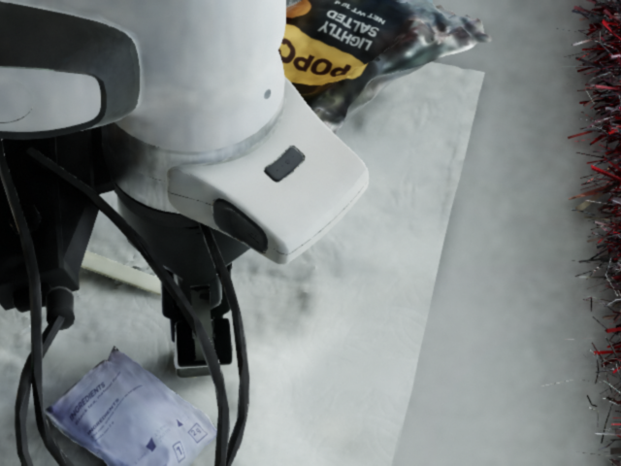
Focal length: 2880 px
- line length the small purple wrapper at x=170, y=429 to the plastic fork at x=122, y=271: 0.11 metres.
- line length the surface at x=434, y=179 to the surface at x=45, y=52: 0.41 metres.
- line length the surface at x=62, y=174 to the surface at x=444, y=35: 0.33 metres.
